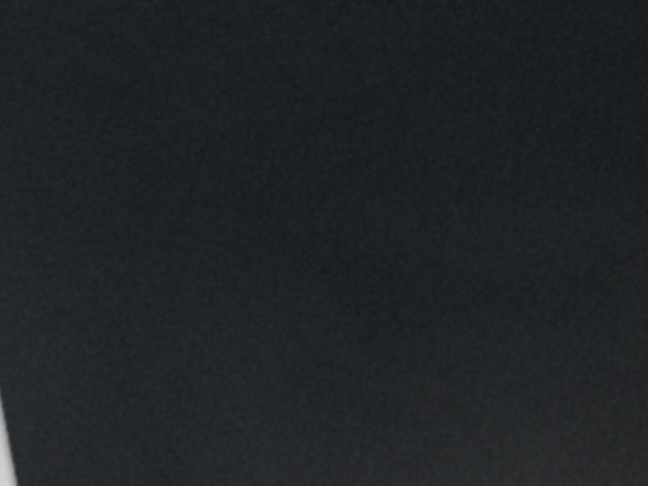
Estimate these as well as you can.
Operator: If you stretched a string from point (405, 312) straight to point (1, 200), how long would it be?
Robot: 45 millimeters
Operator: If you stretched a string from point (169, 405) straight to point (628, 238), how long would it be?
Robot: 59 millimeters
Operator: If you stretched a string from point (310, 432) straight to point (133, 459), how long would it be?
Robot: 24 millimeters
